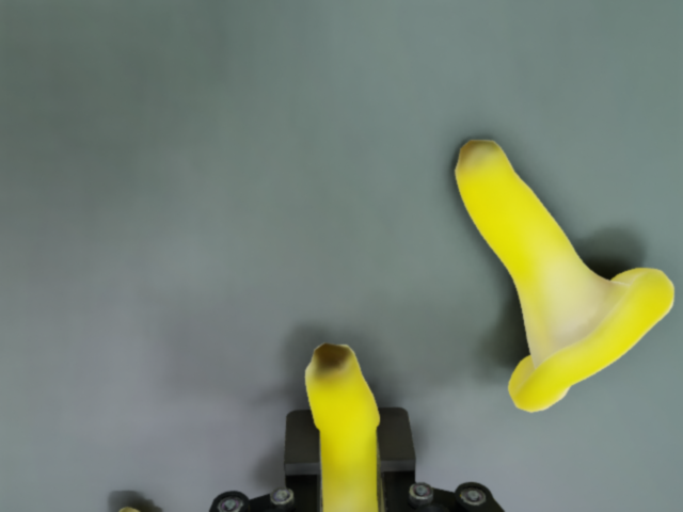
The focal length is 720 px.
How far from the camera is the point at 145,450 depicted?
0.612 feet

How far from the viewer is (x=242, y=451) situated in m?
0.190

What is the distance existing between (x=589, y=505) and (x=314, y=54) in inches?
6.07

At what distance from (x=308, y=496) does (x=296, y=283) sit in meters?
0.049

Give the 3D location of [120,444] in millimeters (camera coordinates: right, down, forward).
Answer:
(-57, 49, 185)

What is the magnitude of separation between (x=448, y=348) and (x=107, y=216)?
0.291ft

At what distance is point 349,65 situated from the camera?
0.149 meters

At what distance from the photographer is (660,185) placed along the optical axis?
16.8 cm

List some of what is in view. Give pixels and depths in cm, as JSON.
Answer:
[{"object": "yellow mushroom", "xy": [570, 310], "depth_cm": 15.8}]

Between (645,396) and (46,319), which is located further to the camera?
(645,396)

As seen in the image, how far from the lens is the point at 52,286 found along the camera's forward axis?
163mm

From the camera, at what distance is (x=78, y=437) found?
0.183 meters

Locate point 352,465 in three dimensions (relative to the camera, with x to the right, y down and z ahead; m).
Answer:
(0.003, 0.047, 0.161)

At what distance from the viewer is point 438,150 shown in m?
0.159

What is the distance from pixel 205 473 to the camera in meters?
0.192

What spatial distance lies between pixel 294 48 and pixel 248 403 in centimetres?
9.0

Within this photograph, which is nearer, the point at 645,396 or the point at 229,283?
the point at 229,283

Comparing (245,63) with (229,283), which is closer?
(245,63)
